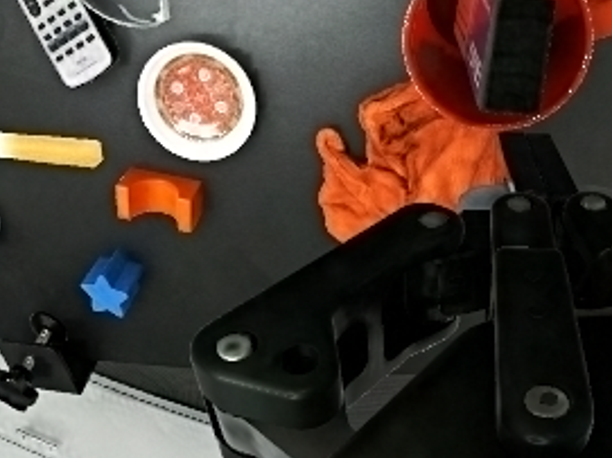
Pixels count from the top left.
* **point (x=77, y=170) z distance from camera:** 19.0 inches.
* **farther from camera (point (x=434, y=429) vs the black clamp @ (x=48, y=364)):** The black clamp @ (x=48, y=364).
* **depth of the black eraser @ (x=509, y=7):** 9.1 inches.
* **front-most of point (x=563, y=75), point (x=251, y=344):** Point (x=251, y=344).
